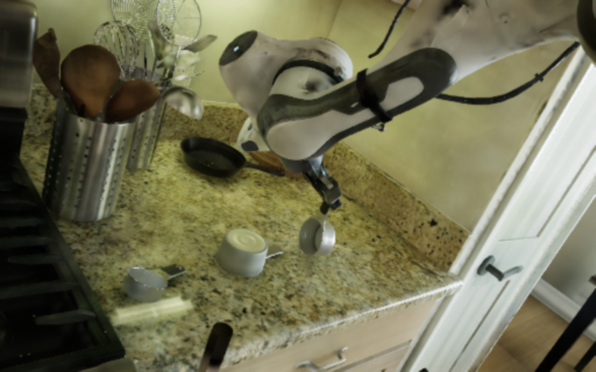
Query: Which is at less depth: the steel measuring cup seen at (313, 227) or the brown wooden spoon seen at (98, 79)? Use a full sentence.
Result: Depth-wise, of the steel measuring cup seen at (313, 227) and the brown wooden spoon seen at (98, 79), the nearer is the brown wooden spoon.
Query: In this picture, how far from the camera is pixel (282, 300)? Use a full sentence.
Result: The camera's distance to pixel (282, 300) comes out to 837 mm.
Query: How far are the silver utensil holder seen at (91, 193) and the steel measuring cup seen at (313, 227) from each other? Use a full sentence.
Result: The steel measuring cup seen at (313, 227) lies at a distance from the silver utensil holder seen at (91, 193) of about 408 mm.
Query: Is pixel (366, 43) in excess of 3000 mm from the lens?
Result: nope
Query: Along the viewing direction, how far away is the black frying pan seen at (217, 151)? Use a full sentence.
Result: In this image, the depth of the black frying pan seen at (217, 151) is roughly 1249 mm.
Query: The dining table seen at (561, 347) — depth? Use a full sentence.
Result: By my estimate, the dining table seen at (561, 347) is 2062 mm from the camera.
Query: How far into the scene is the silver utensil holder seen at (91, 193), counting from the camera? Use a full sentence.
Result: The silver utensil holder seen at (91, 193) lies at roughly 810 mm from the camera.
